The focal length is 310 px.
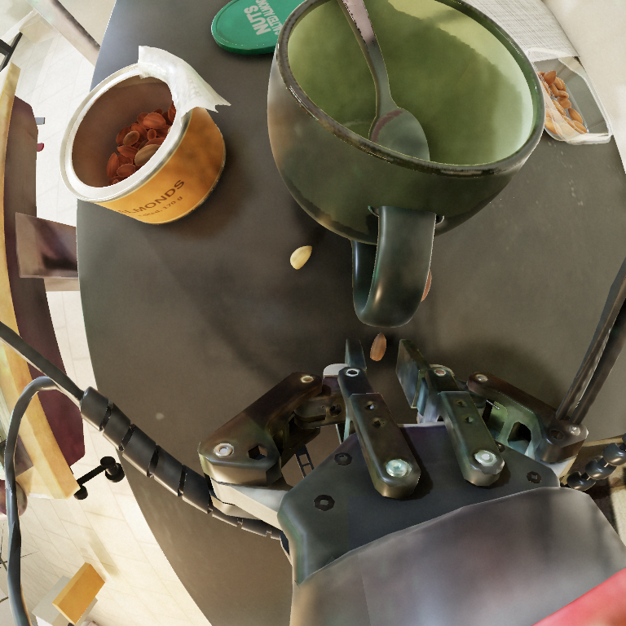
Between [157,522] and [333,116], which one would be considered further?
[157,522]

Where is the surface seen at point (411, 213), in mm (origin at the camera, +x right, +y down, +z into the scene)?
(29, -29, 83)

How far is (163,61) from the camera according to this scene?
102mm

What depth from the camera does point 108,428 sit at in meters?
0.08

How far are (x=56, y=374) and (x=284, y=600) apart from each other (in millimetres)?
285

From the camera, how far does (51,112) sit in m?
0.87

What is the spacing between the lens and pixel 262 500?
0.07 m

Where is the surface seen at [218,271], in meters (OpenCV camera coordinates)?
(-0.057, -0.025, 0.178)

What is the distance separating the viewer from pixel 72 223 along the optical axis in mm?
911

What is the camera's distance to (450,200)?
7.7cm

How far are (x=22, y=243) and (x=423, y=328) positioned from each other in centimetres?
45.7

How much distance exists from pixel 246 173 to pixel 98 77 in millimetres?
198

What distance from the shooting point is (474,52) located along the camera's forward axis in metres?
0.08

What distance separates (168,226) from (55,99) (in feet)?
5.65

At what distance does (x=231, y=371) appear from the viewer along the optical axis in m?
0.18

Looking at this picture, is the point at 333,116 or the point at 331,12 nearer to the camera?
the point at 331,12

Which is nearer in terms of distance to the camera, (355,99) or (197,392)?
(355,99)

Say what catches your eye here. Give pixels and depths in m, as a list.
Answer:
- spoon (406, 127): 0.129 m
- open can (191, 177): 0.143 m
